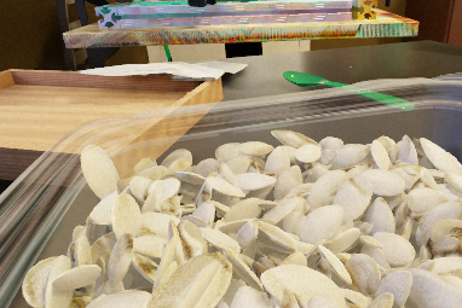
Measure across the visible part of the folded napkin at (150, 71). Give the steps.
Physical span ≈ 16.7 cm
Opposite edges: (77, 71), (236, 71)
Span in pixels = 236 - 77 = 159 px
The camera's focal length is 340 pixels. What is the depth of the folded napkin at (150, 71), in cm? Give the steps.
Depth = focal length * physical span / span in pixels = 340 * 16.7 / 159 = 35.7 cm
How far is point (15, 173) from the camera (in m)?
0.22
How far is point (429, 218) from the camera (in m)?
0.11
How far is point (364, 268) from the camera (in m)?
0.09
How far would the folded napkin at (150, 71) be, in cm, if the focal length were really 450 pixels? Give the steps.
Depth = focal length * physical span / span in pixels = 450 * 16.7 / 159 = 47.3 cm
